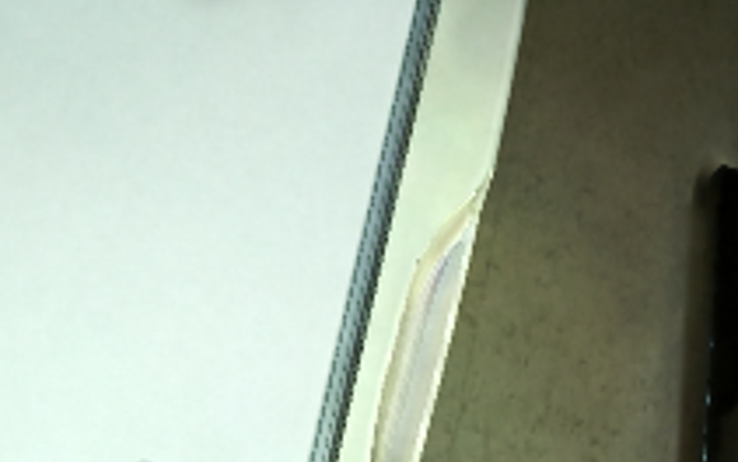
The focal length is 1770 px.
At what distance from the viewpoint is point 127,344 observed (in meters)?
0.657

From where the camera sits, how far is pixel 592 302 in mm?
1719

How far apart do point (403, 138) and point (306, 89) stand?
0.050 meters

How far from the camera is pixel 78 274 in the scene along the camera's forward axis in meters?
0.665

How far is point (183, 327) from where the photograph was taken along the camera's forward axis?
2.187 feet

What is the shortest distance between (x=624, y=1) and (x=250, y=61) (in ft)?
4.017

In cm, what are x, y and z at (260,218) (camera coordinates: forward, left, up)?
(69.7, 4.3, 0.5)

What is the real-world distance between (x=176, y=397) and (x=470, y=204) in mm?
163

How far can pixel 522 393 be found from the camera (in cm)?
165.3

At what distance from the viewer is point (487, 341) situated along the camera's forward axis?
166.9 centimetres

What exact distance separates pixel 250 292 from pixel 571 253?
1.085 metres

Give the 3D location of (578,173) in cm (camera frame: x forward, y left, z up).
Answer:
(178.4, -20.9, 5.7)

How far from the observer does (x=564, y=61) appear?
1844 millimetres

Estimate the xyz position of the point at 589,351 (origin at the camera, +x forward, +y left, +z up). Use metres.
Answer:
(1.693, -0.210, -0.115)

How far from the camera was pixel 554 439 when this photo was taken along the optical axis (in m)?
1.640

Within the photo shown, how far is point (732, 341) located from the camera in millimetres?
1625
